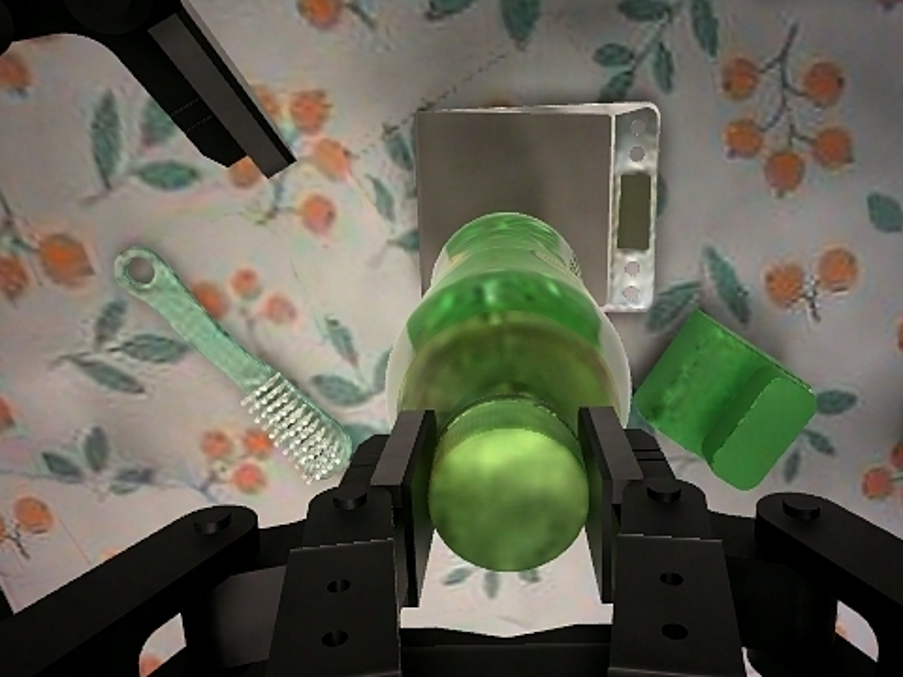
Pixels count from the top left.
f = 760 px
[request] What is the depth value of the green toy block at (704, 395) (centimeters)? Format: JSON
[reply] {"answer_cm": 38.7}
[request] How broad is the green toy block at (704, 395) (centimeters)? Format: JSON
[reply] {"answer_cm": 8.1}
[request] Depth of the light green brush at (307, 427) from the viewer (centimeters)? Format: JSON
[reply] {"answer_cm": 41.6}
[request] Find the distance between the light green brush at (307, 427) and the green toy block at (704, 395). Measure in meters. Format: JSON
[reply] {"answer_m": 0.212}
